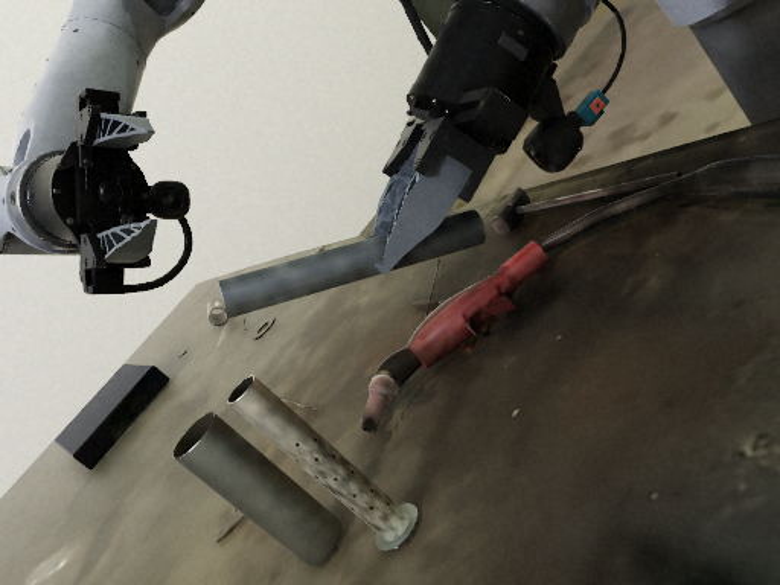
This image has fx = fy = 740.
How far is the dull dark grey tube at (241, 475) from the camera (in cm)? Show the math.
Physical span ≈ 13.8 cm
Endpoints: (187, 429), (331, 552)
Span in the image = sqrt((331 - 187)^2 + (552 - 429)^2) = 189 px
Distance = focal length * physical span / span in the image = 740 * 13.8 / 189 = 54.0 cm
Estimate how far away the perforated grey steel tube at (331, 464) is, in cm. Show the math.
Physical span ≈ 15.4 cm
Endpoints: (243, 381), (408, 538)
Span in the image = sqrt((408 - 243)^2 + (538 - 381)^2) = 228 px
Distance = focal length * physical span / span in the image = 740 * 15.4 / 228 = 50.0 cm
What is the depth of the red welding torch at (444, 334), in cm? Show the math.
Physical span ≈ 19.9 cm
Endpoints: (365, 405), (543, 248)
Span in the image = sqrt((543 - 365)^2 + (405 - 248)^2) = 237 px
Distance = focal length * physical span / span in the image = 740 * 19.9 / 237 = 62.1 cm
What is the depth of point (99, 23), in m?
0.70
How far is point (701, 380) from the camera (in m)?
0.41
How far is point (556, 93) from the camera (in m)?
0.44
